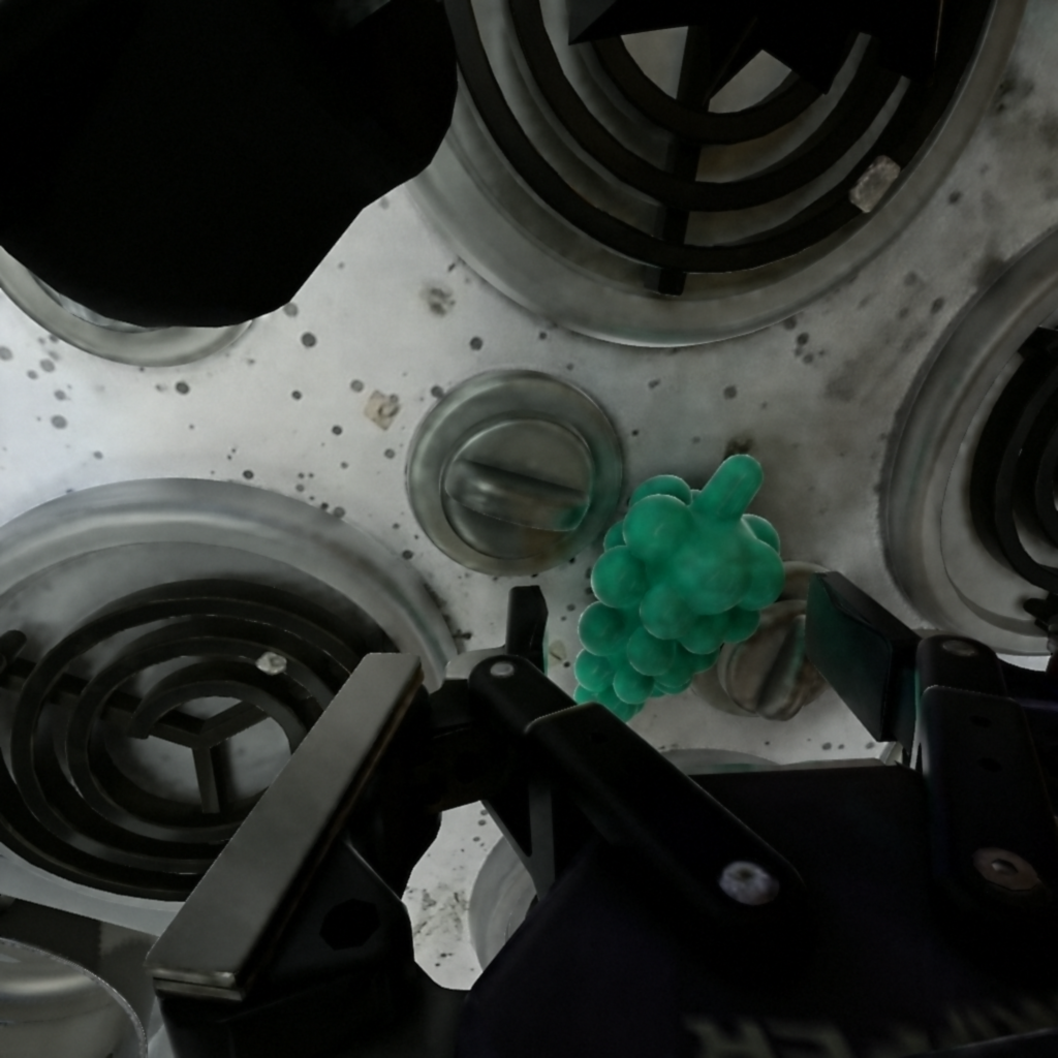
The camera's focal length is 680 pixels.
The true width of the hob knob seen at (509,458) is 3.7 cm.
